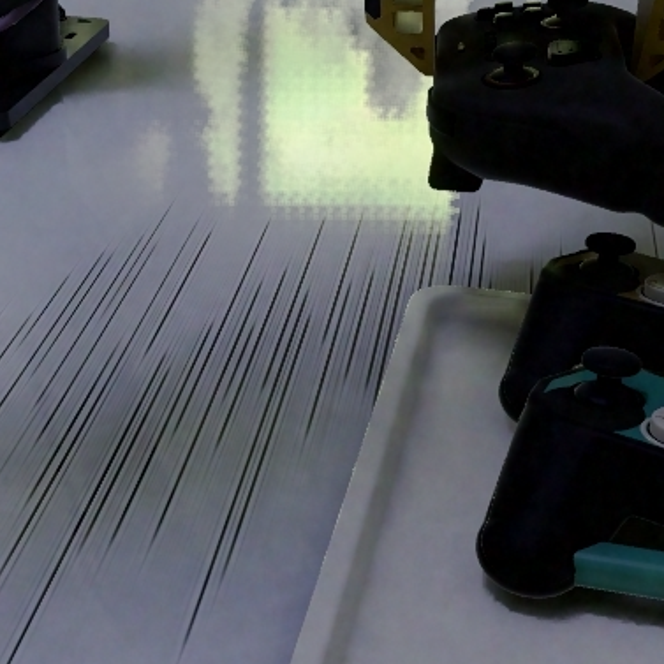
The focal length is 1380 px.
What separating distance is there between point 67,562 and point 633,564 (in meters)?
0.173

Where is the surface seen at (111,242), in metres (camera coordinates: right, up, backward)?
(-0.105, 0.043, -0.650)

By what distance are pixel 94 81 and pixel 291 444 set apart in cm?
43.2

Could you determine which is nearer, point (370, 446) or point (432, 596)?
point (432, 596)

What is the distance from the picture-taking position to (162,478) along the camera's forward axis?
0.480 meters

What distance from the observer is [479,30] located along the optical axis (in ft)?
1.822

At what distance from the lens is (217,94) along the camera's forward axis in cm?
84.5

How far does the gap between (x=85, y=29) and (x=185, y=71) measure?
7.9 centimetres

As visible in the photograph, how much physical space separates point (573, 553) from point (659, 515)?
2.9 centimetres

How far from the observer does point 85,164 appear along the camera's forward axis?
2.418ft

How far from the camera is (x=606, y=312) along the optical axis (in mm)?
505

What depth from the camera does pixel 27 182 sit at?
2.338 ft

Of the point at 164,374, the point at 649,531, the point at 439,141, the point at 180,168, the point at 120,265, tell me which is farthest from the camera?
the point at 180,168

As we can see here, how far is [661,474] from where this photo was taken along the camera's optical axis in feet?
1.361

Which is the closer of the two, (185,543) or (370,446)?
(185,543)

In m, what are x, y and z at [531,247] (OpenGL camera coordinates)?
(0.093, 0.040, -0.660)

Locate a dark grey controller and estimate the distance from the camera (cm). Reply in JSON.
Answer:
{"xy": [543, 60], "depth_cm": 51.4}

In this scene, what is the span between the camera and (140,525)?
0.455 meters
